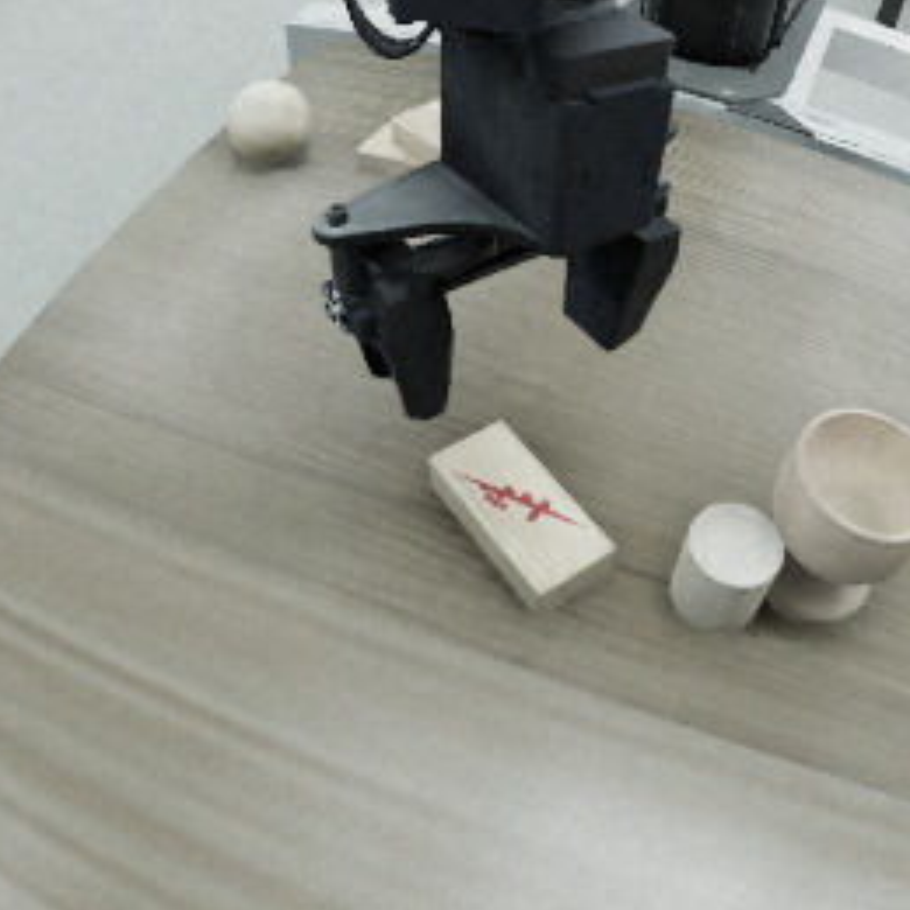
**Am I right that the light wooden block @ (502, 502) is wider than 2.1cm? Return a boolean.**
True

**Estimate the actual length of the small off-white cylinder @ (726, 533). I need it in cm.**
4.1cm.

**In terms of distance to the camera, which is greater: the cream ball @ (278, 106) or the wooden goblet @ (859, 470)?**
The cream ball.

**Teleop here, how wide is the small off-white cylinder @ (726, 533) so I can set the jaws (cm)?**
2.7cm.

